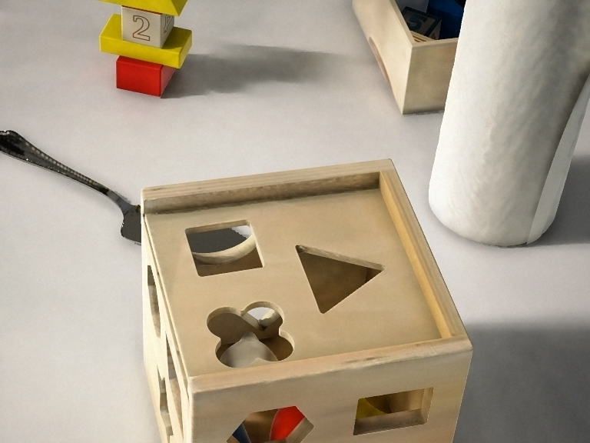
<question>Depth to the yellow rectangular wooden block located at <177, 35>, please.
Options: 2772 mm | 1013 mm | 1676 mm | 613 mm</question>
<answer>1013 mm</answer>
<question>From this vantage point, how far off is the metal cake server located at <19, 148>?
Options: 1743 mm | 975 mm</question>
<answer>975 mm</answer>
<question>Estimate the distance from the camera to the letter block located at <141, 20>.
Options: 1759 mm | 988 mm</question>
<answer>988 mm</answer>
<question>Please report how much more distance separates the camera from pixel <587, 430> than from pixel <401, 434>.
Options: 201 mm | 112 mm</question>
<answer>112 mm</answer>
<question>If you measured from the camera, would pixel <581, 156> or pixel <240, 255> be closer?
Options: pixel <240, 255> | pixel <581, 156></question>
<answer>pixel <240, 255></answer>
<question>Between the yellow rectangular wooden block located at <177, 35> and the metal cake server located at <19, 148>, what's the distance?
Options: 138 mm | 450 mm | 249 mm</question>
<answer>138 mm</answer>
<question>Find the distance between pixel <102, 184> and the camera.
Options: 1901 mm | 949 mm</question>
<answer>949 mm</answer>
